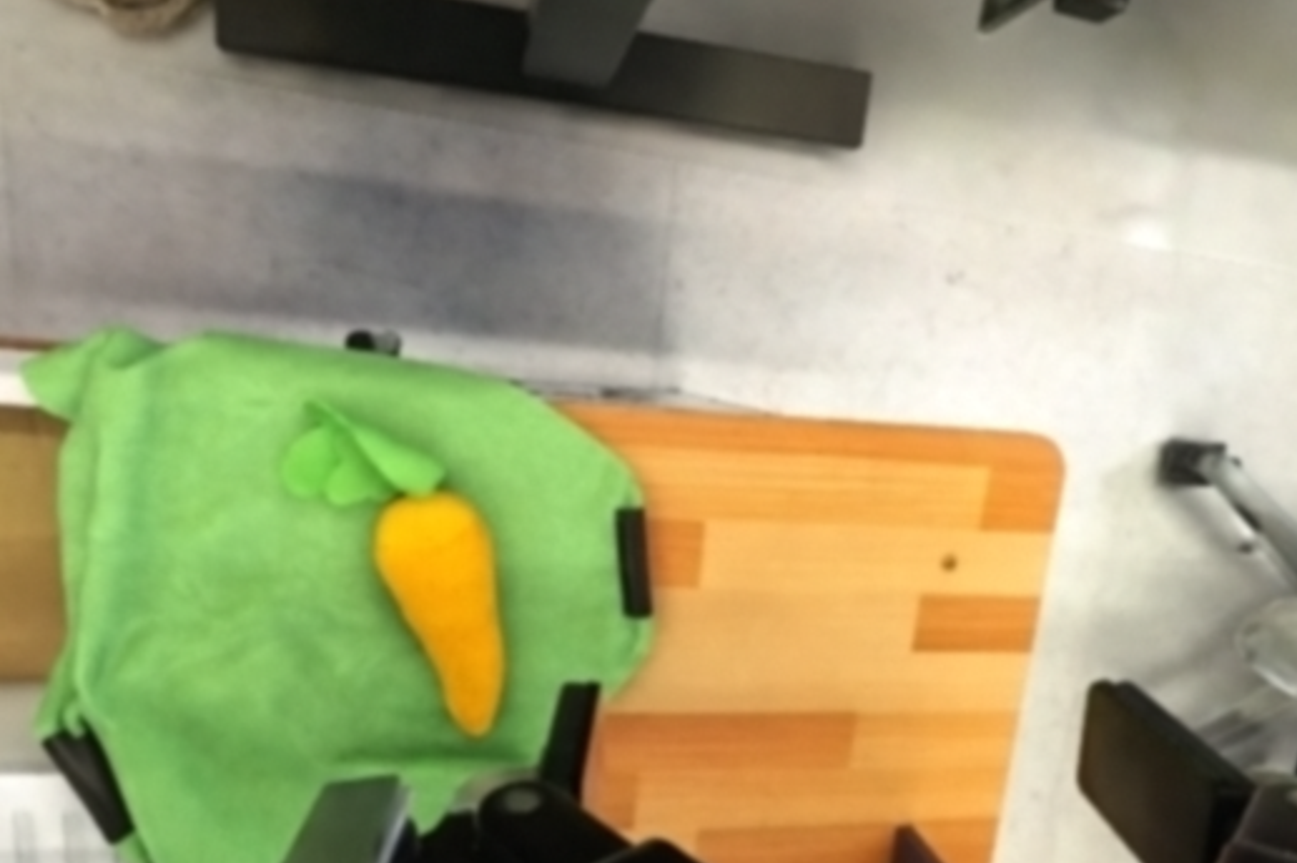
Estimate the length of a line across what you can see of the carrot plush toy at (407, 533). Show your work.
Physical span ≈ 12.7 cm
Edges: (309, 399), (504, 666)
Span in the image = sqrt((504 - 309)^2 + (666 - 399)^2) = 331 px
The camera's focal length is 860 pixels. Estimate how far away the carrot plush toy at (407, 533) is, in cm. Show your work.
Distance = focal length * physical span / span in the image = 860 * 12.7 / 331 = 33.0 cm
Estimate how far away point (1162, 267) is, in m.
1.013
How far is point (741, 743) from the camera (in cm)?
40.8
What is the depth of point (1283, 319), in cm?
106.1
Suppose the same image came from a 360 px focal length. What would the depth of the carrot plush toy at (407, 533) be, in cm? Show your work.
Distance = focal length * physical span / span in the image = 360 * 12.7 / 331 = 13.8 cm
